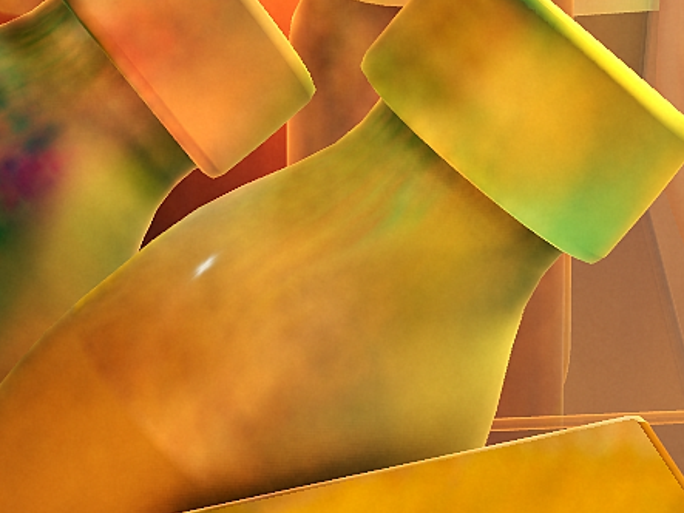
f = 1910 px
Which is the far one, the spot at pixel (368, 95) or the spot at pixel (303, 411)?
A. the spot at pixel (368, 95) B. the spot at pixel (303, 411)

A

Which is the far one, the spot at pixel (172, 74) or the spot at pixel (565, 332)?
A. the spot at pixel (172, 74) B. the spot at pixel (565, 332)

B

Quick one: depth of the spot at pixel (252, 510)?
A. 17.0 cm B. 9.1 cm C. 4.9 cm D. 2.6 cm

A

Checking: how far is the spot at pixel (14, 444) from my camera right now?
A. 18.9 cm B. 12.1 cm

A

